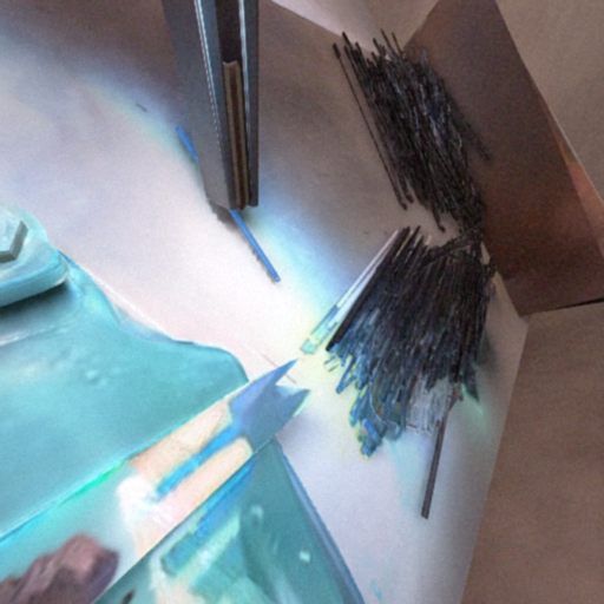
The spot at pixel (306, 130) and the thin blue rod near (241, 224) sit about 128 mm from each other.
From the viewpoint of this photo, the thin blue rod near (241, 224) is 118 mm away.
Seen from the camera, the spot at pixel (188, 65) lies at a depth of 78 mm.
